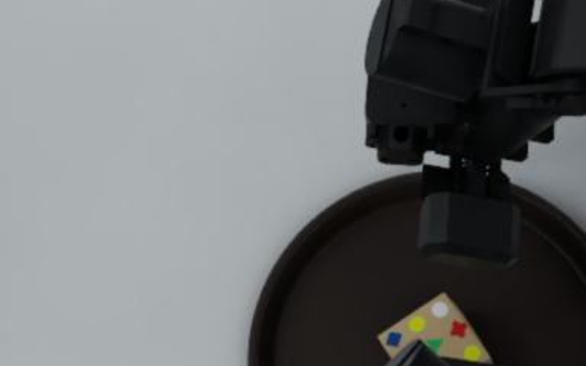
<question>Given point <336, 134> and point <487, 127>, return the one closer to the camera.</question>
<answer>point <487, 127></answer>
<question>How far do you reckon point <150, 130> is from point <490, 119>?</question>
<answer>1 foot</answer>
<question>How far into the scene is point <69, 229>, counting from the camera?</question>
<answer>4 feet</answer>
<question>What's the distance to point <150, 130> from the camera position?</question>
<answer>4 feet</answer>
